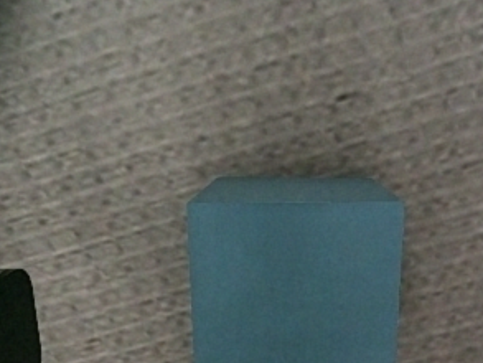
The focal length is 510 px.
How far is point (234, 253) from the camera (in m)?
0.121
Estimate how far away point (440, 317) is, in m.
0.177
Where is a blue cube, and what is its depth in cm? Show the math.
Position in the image: (295, 304)
Edge pixels: (191, 287), (400, 287)
Size in pixels = 400 - 191 = 209 px
Actual size ≈ 5.0 cm
Depth = focal length * actual size / size in pixels = 510 * 5.0 / 209 = 12.2 cm
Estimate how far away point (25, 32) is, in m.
0.157
